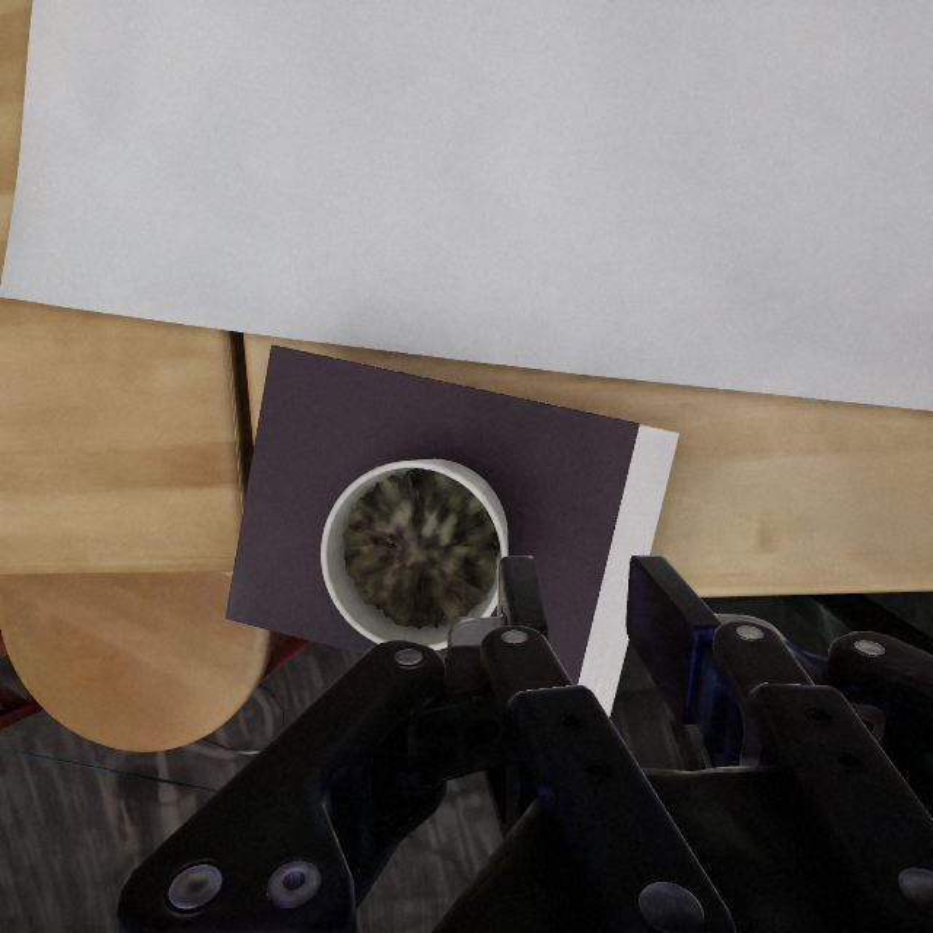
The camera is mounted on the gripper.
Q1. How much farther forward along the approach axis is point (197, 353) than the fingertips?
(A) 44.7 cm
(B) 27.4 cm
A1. B

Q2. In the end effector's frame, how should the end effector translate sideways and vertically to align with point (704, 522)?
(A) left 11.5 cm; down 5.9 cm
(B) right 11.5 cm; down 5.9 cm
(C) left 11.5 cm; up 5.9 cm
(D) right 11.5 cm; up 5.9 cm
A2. B

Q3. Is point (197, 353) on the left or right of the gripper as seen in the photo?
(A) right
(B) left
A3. B

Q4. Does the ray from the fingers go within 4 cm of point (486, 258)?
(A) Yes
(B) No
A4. B

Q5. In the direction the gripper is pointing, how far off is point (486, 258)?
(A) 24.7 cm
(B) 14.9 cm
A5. A

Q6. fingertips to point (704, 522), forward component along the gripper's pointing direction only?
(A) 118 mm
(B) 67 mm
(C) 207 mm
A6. C

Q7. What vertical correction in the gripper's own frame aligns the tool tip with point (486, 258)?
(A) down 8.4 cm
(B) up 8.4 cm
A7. B

